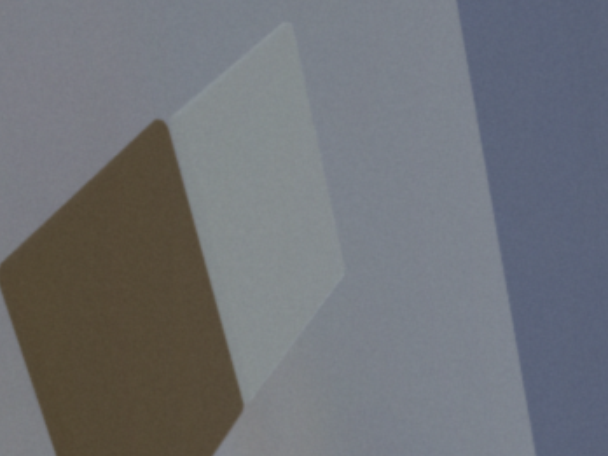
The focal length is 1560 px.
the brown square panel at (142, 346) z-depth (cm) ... 38.2
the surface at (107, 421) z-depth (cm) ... 36.5
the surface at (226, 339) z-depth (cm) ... 42.6
